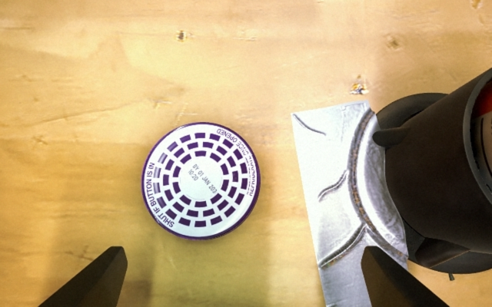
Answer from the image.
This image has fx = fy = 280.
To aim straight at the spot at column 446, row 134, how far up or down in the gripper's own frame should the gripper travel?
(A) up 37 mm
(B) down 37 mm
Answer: A
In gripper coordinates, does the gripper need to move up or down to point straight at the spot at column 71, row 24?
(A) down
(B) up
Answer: B
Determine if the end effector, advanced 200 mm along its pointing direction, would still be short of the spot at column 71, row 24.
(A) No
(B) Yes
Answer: A
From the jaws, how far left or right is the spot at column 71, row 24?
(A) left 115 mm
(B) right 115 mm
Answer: A
